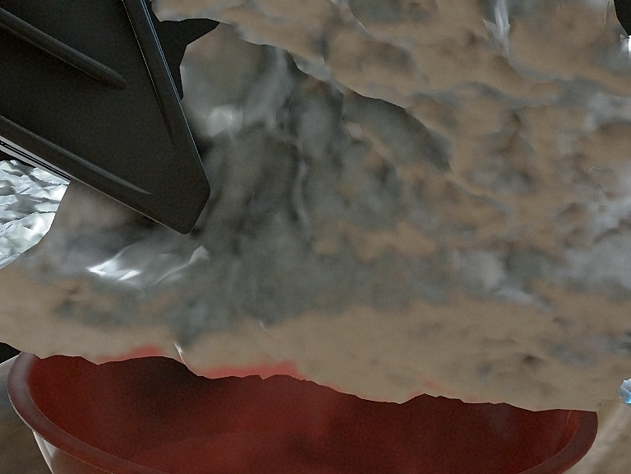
**Determine whether point (100, 276) is located at a distance greater than 760 millimeters from the camera. Reply YES or NO.**
NO

**How far is point (176, 73) from where the picture was taken?**
Close to 2005 millimeters.

**Say the depth of point (391, 216).**
Approximately 357 millimeters.

